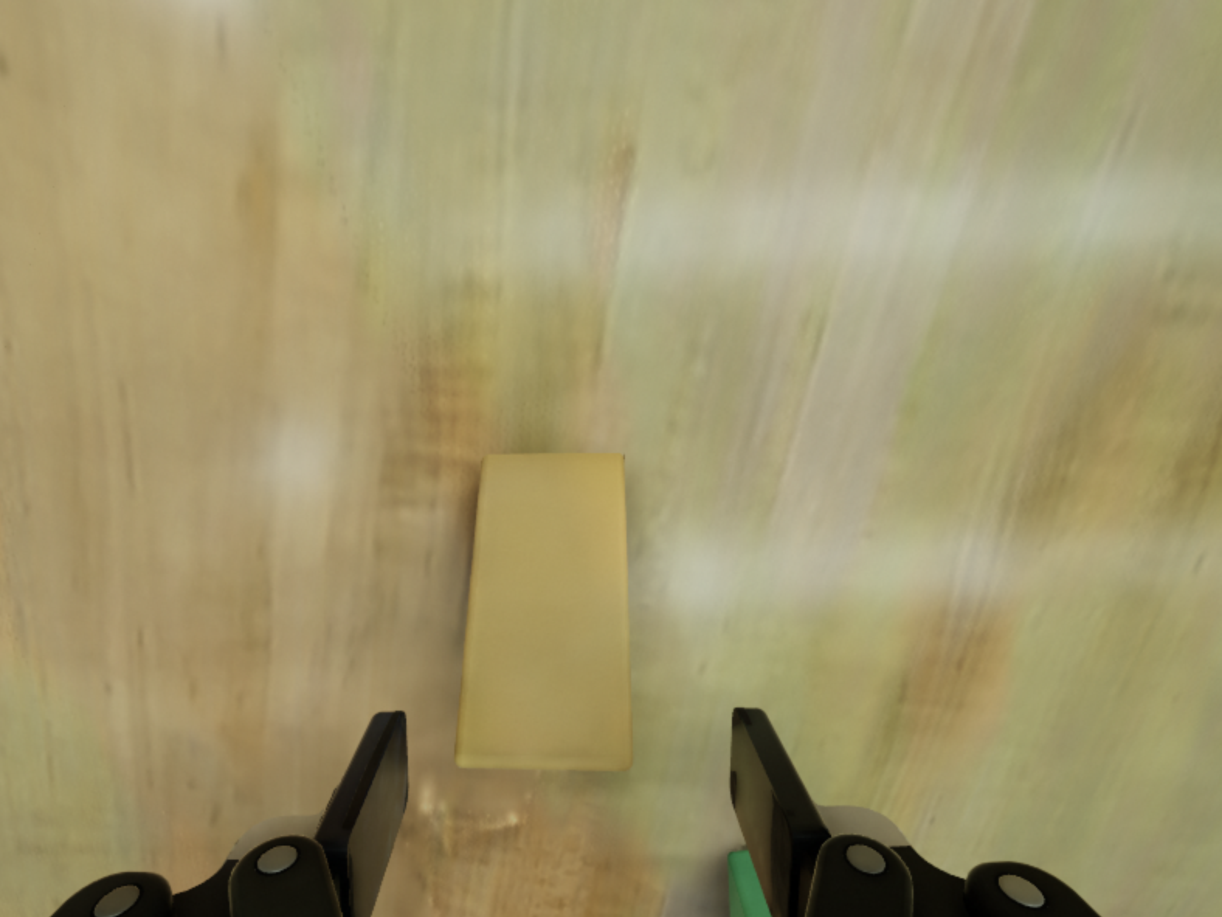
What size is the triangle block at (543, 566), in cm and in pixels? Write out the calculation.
Physical size ≈ 7.2 cm
Opposite edges: (543, 453), (543, 769)
Apparent size = 769 - 453 = 316 px
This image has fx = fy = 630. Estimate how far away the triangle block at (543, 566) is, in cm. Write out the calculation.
Distance = focal length × physical size / apparent size = 630 × 7.2 / 316 = 14.4 cm
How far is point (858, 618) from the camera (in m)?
0.18
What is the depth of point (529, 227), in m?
0.14
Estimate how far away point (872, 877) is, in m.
0.09
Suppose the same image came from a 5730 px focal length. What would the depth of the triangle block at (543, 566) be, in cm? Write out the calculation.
Distance = focal length × physical size / apparent size = 5730 × 7.2 / 316 = 130.6 cm
